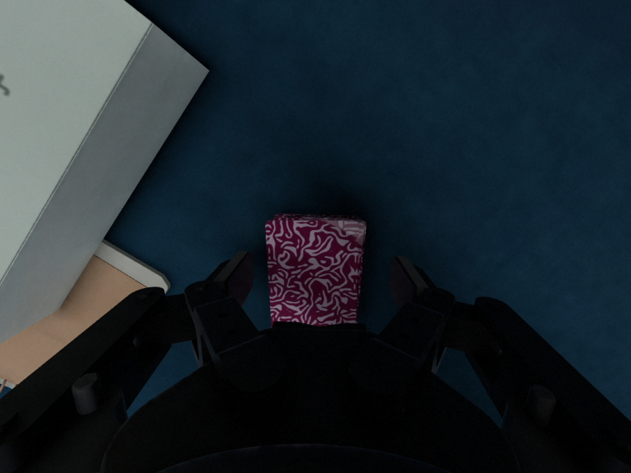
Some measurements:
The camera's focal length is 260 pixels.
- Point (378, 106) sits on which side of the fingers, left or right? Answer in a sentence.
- Horizontally, point (378, 106) is offset from the gripper to the right.
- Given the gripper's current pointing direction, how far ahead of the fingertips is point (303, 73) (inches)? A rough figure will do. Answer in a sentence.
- Projected onto the approach axis, the distance from the fingertips to point (303, 73) comes to 1 in.
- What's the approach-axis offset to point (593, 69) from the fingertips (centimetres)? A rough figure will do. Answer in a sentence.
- Ignoring sideways offset, point (593, 69) is ahead of the fingertips along the gripper's pointing direction by 3 cm.
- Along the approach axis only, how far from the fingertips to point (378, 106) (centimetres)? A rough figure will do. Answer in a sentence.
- Counting only the direction the gripper points, point (378, 106) is ahead of the jaw tips by 3 cm.
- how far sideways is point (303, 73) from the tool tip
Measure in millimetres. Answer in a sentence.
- The left/right displacement of point (303, 73) relative to the tool tip is 11 mm to the left.
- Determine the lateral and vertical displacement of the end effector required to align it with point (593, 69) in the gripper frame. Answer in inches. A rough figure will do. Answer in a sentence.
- Move the gripper 6 in to the right and 4 in up.
